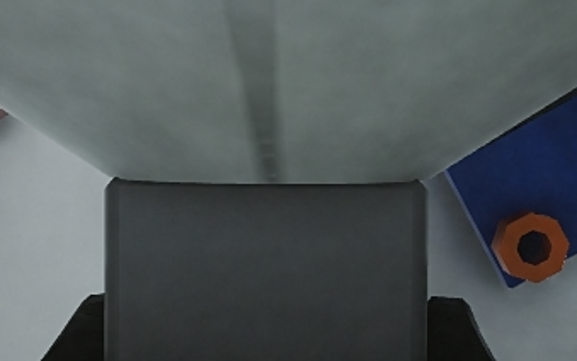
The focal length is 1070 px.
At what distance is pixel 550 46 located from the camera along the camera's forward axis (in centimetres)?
9.3

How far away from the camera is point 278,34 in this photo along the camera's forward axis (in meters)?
0.083

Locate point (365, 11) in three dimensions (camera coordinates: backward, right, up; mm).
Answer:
(-81, 6, 13)

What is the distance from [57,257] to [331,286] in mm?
246

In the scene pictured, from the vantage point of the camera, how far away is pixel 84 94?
0.095 m

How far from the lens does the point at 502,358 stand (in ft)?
1.135

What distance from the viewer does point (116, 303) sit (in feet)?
0.366

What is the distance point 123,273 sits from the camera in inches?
4.37

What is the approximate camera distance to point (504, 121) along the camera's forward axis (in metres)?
0.107

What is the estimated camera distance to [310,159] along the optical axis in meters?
0.100

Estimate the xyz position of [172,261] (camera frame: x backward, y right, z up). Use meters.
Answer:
(-0.111, -0.012, -0.008)

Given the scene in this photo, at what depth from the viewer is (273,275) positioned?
111 mm

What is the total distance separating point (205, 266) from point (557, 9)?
0.045 metres

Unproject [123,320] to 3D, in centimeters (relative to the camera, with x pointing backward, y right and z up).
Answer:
(-11.1, -1.7, -1.5)
